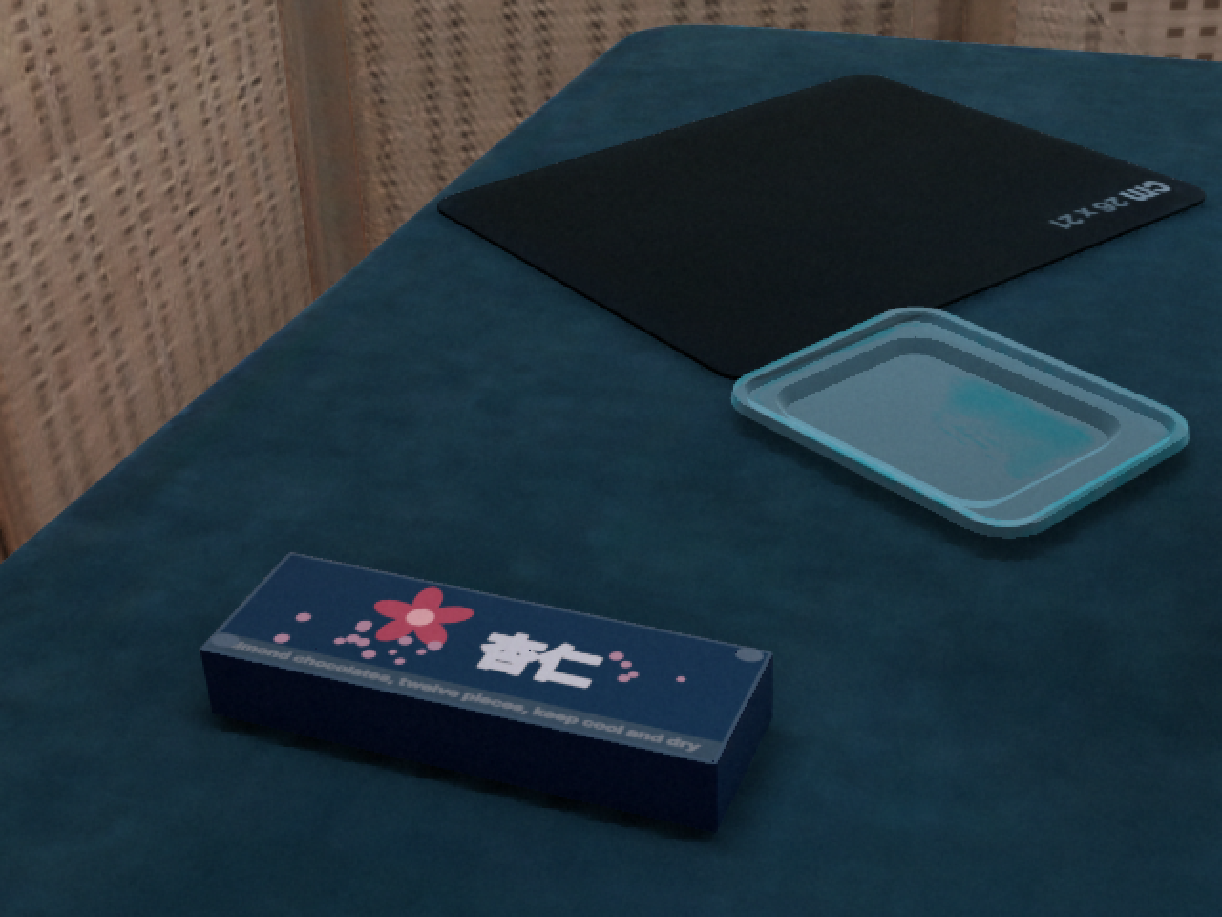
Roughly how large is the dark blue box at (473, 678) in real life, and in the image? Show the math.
Physical size ~ 16.5 cm
Edges: (227, 620), (757, 746)
Size in the image = sqrt((757 - 227)**2 + (746 - 620)**2) = 545 px
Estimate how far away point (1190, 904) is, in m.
0.450
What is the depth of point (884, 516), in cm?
61.2
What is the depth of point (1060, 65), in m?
1.016
